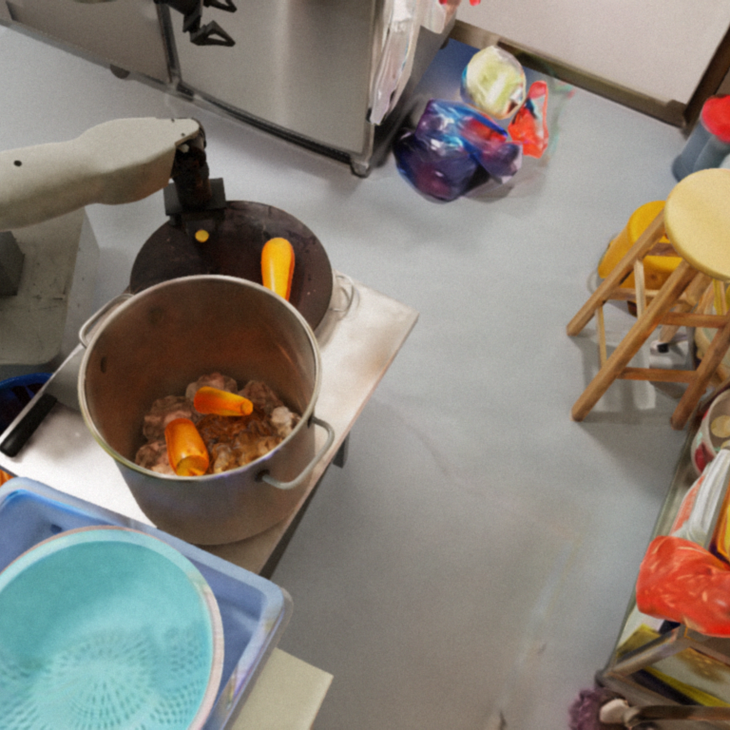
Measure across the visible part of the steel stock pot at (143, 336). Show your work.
Physical span ≈ 40.0 cm
Opposite edges: (170, 280), (247, 537)
Span in the image = √((247 − 170)² + (537 − 280)²) = 268 px
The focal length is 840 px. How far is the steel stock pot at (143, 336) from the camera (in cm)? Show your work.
Depth = focal length × physical span ÷ span in the image = 840 × 40.0 ÷ 268 = 125.4 cm
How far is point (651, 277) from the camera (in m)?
2.318
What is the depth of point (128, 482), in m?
1.174
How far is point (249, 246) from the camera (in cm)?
153.2
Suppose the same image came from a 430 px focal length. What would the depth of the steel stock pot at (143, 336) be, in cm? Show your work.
Depth = focal length × physical span ÷ span in the image = 430 × 40.0 ÷ 268 = 64.2 cm
